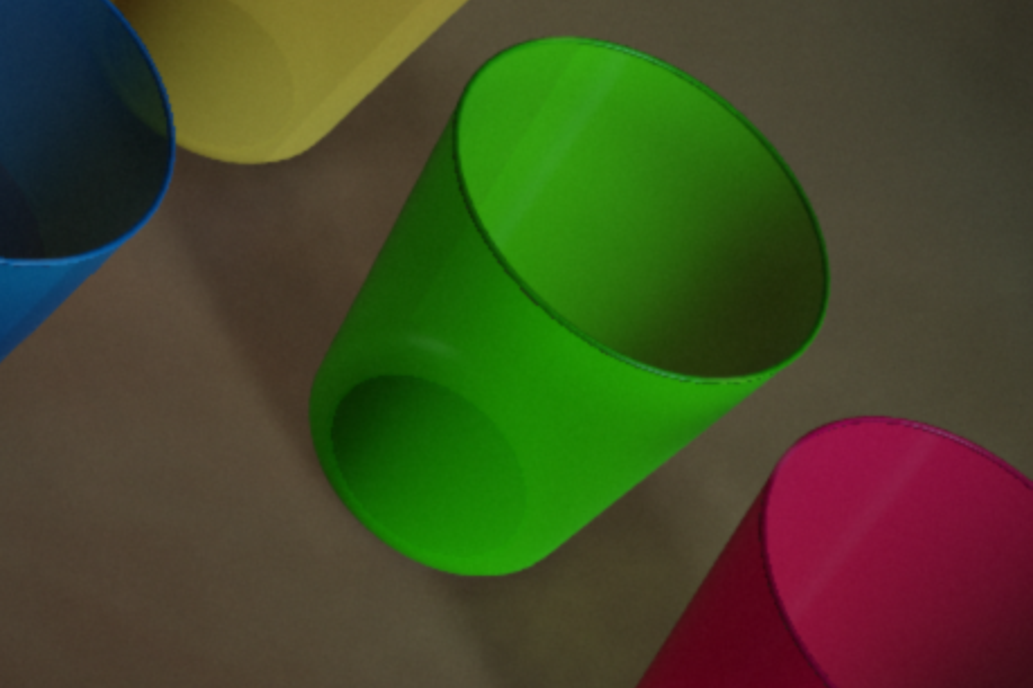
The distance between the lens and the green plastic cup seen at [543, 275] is 93.8 centimetres.
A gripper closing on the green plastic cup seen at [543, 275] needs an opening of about 7.0 centimetres.
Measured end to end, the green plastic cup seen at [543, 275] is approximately 10.2 centimetres.
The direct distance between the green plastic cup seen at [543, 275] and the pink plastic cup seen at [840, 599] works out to 8.6 centimetres.
